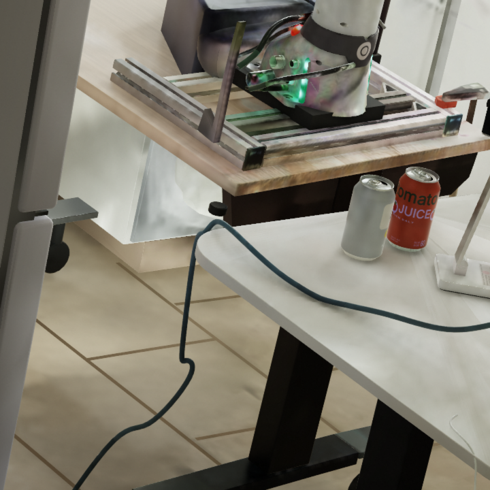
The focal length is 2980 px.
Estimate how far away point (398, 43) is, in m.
6.327
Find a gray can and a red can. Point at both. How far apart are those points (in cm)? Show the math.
Gray can: pixel (373, 226), depth ≈ 456.1 cm
Red can: pixel (425, 191), depth ≈ 461.6 cm
Difference in the image plane ≈ 9.7 cm
Depth difference = 461.6 - 456.1 = 5.5 cm
Distance = √(difference in the image plane² + depth difference²) = √(9.7² + 5.5²) = 11.2 cm
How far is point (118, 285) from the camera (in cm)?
607.0
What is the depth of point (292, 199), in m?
4.888
